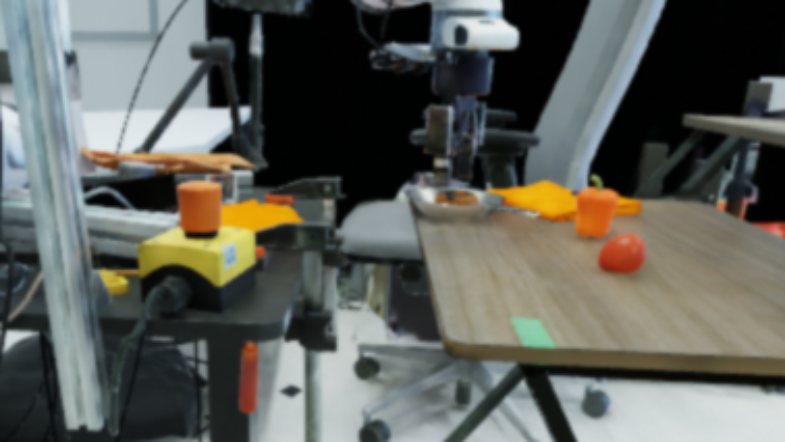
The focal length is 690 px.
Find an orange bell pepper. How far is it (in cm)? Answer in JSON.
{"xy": [599, 225], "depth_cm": 83.8}
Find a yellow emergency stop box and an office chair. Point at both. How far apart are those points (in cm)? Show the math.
Yellow emergency stop box: pixel (221, 260), depth ≈ 56.5 cm
Office chair: pixel (634, 13), depth ≈ 133.3 cm
Gap across the image ≈ 85.9 cm
Depth gap = 133.3 − 56.5 = 76.8 cm
Straight-line distance = √(gap across the image² + depth gap²) = √(85.9² + 76.8²) = 115.2 cm
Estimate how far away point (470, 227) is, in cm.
90.1
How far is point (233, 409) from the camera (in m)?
0.87
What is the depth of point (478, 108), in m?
0.97
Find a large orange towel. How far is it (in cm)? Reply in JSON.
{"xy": [208, 162], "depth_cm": 95.7}
